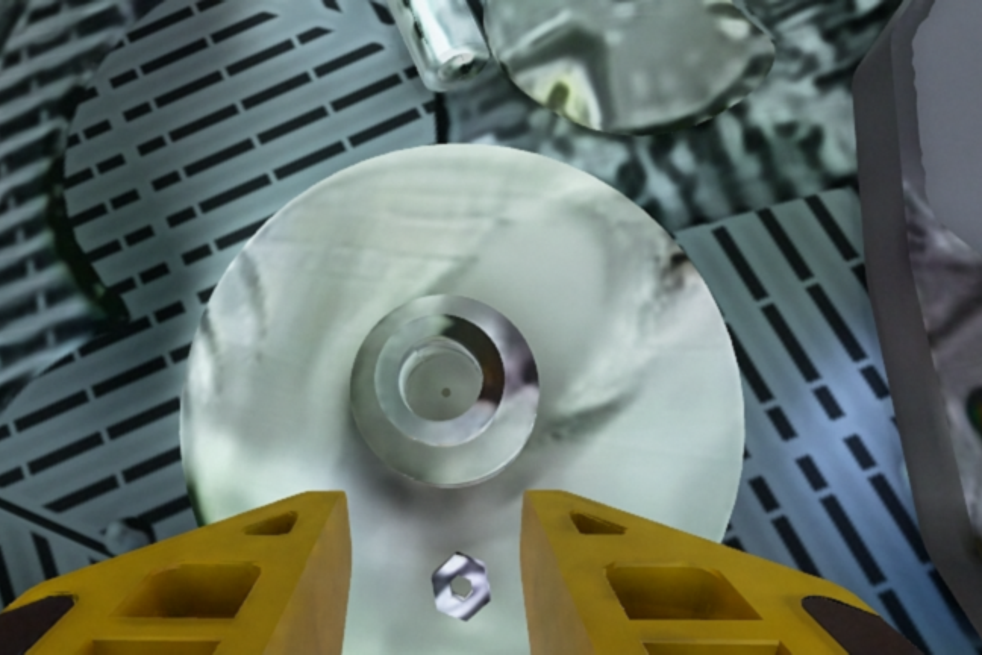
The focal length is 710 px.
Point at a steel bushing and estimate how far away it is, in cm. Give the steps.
Position in the image: (432, 40)
Edges: (409, 49), (474, 20)
Span in pixels = √((474 - 409)² + (49 - 20)²) = 71 px
Actual span ≈ 2.3 cm
Depth = focal length · actual span / span in pixels = 710 · 2.3 / 71 = 23.0 cm
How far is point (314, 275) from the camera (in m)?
0.18
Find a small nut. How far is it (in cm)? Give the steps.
Position in the image: (443, 584)
Edges: (438, 610), (484, 563)
Span in pixels = √((484 - 438)² + (610 - 563)²) = 66 px
Actual span ≈ 1.4 cm
Depth = focal length · actual span / span in pixels = 710 · 1.4 / 66 = 15.1 cm
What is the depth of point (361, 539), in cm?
16.2
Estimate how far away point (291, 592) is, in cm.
6.5
